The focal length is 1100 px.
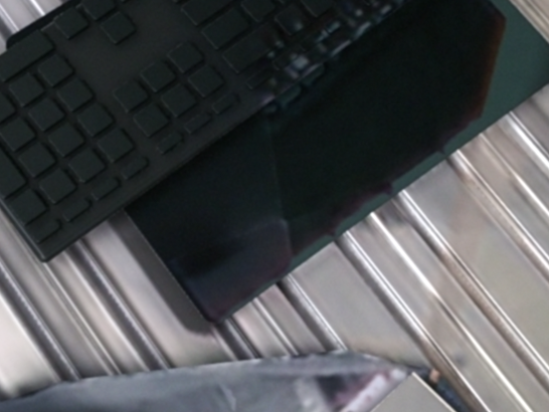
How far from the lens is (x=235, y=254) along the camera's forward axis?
59.6cm

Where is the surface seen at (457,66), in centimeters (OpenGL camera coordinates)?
(10.6, 8.1, -63.4)

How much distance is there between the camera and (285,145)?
0.62 m

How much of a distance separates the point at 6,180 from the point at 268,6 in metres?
0.17

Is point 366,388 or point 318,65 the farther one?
point 318,65

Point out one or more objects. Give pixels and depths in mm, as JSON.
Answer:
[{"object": "keyboard", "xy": [100, 63], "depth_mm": 615}]

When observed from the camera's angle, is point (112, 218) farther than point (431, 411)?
Yes

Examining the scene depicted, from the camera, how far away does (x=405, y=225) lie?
0.61 metres

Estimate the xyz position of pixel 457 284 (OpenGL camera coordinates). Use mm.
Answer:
(100, -42, -596)

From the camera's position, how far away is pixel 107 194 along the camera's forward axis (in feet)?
1.93

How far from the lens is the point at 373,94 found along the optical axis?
627mm

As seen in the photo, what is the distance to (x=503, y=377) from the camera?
0.58 m

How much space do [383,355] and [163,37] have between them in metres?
0.22

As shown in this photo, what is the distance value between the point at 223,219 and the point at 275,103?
0.247 feet

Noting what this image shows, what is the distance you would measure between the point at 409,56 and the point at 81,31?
189mm

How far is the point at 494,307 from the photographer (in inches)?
23.46

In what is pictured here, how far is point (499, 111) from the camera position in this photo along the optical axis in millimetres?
625
